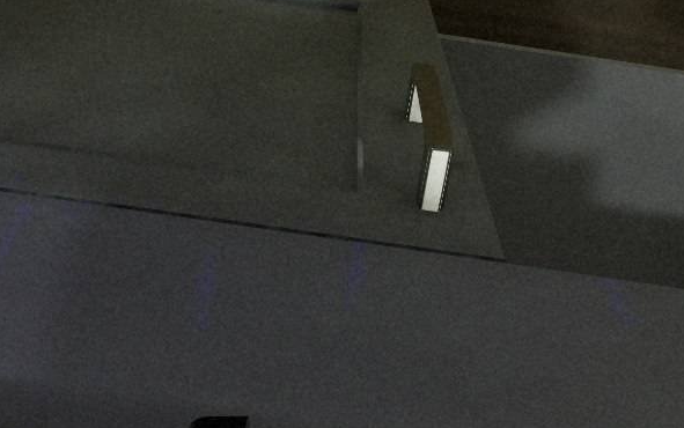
**Question:** What distance is the surface at (x=406, y=421) from the camera at (inches)? Leave out the unit.
**Answer:** 14.3

**Question:** which is deeper the surface at (x=351, y=150) or the surface at (x=475, y=61)
**Answer:** surface at (x=475, y=61)

**Question:** Estimate depth: the surface at (x=395, y=0). (in inches) Leave out the unit.
**Answer:** 40.5

**Question:** Is the distance from the camera to the surface at (x=436, y=101) greater than the distance to the surface at (x=608, y=360)? Reply YES or NO.
**Answer:** YES

**Question:** Let me know the depth of the surface at (x=53, y=141). (in inches) Leave out the unit.
**Answer:** 23.0

**Question:** Give the 3D distance separating the surface at (x=608, y=360) and the surface at (x=475, y=61). (in inches) Leave out the unit.
**Answer:** 25.5

